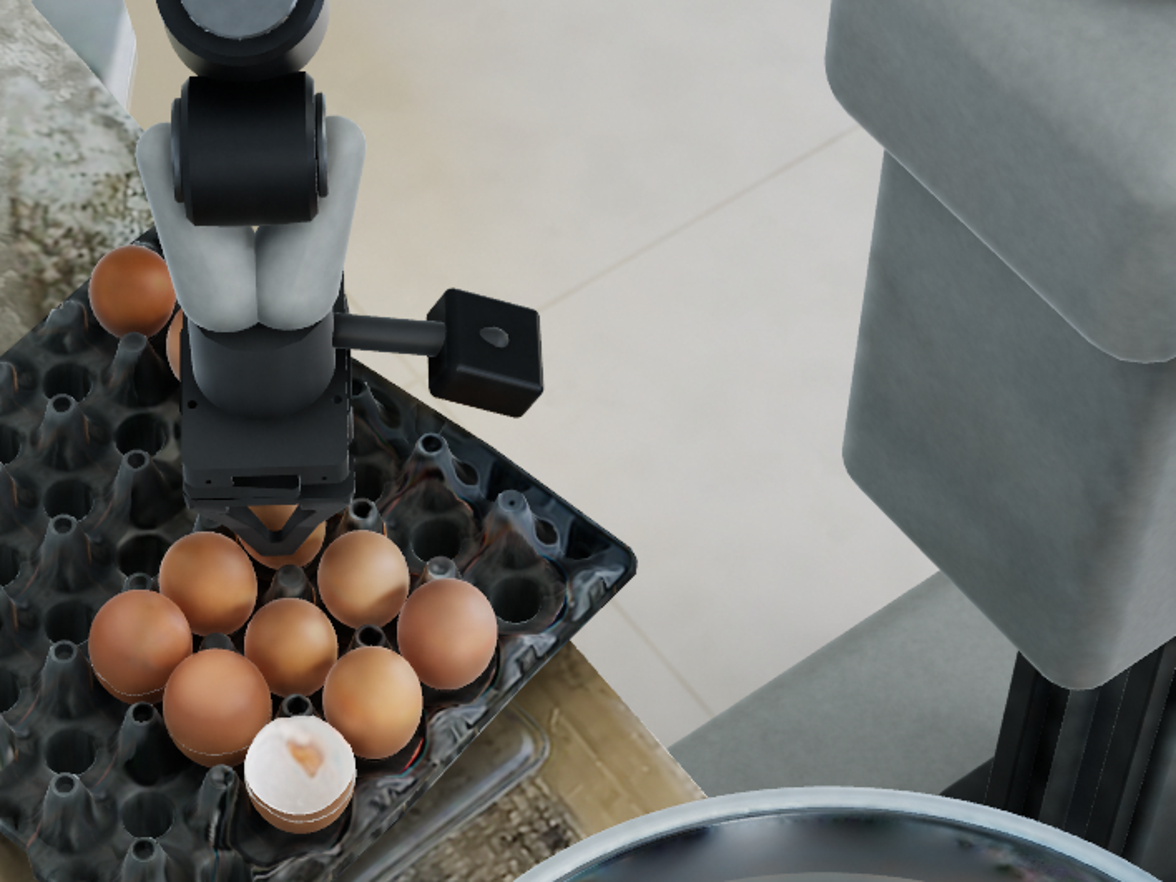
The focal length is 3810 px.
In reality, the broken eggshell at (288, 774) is 0.05m wide.
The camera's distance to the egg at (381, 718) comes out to 1.52m.
